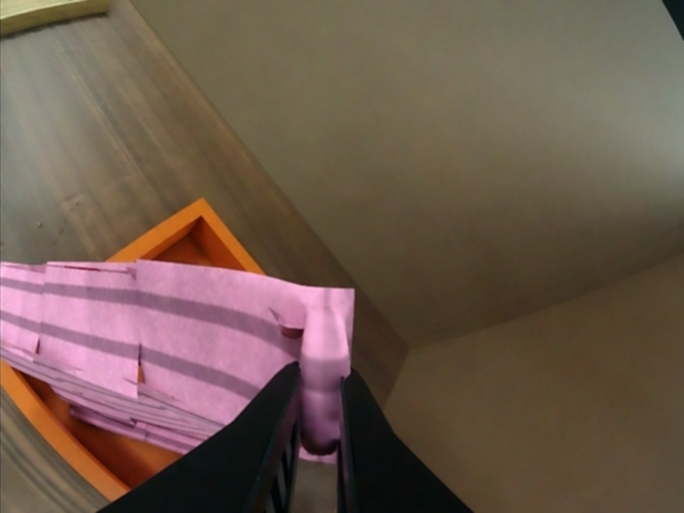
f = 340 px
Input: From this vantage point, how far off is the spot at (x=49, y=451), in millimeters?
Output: 253 millimeters or so.
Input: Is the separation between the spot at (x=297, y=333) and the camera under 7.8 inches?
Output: yes
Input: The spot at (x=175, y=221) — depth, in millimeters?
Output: It's about 432 millimeters away.
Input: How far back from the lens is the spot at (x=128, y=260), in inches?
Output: Depth: 14.4 inches.
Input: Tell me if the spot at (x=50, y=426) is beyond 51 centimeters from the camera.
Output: no
